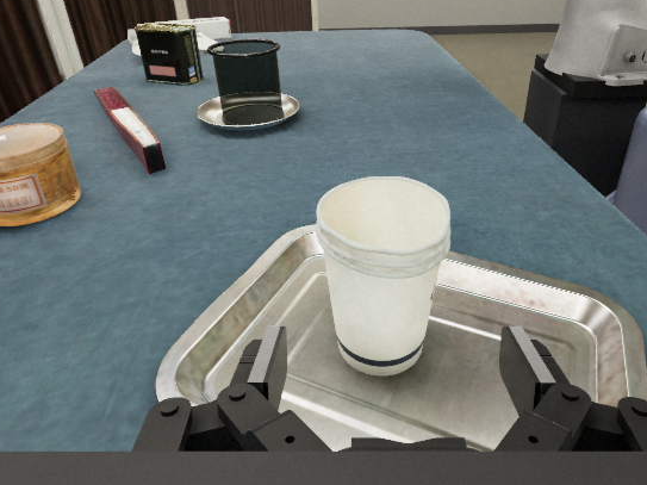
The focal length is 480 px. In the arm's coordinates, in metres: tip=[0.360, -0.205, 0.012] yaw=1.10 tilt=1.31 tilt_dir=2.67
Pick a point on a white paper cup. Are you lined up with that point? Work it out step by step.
White paper cup: pixel (392, 335)
Spot straight below the gripper: (388, 465)
Offset right in the picture ≈ 0.004 m
Offset up in the picture ≈ 0.048 m
Picture right, in the arm's axes = (cos(yaw), sin(yaw)) = (cos(1.10), sin(1.10)) = (0.454, 0.891)
Picture up, in the arm's axes = (-sin(yaw), cos(yaw)) = (-0.891, 0.454)
Move = offset right × picture right + offset up × picture up = 0.004 × (0.454, 0.891) + 0.048 × (-0.891, 0.454) = (-0.041, 0.025) m
Goal = tip + move = (0.360, -0.205) + (-0.041, 0.025) = (0.319, -0.180) m
Length of the move = √((-0.041)² + 0.025²) = 0.048 m
Lined up (within 0.02 m)? 0.048 ≥ 0.02, so no
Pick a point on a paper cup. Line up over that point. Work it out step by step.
Paper cup: pixel (379, 232)
Spot straight below the gripper: (388, 465)
Offset right in the picture ≈ -0.002 m
Offset up in the picture ≈ 0.109 m
Picture right, in the arm's axes = (cos(yaw), sin(yaw)) = (cos(1.10), sin(1.10)) = (0.454, 0.891)
Picture up, in the arm's axes = (-sin(yaw), cos(yaw)) = (-0.891, 0.454)
Move = offset right × picture right + offset up × picture up = -0.002 × (0.454, 0.891) + 0.109 × (-0.891, 0.454) = (-0.098, 0.048) m
Goal = tip + move = (0.360, -0.205) + (-0.098, 0.048) = (0.262, -0.157) m
Length of the move = √((-0.098)² + 0.048²) = 0.109 m
Lined up already (within 0.02 m)? 0.109 ≥ 0.02, so no
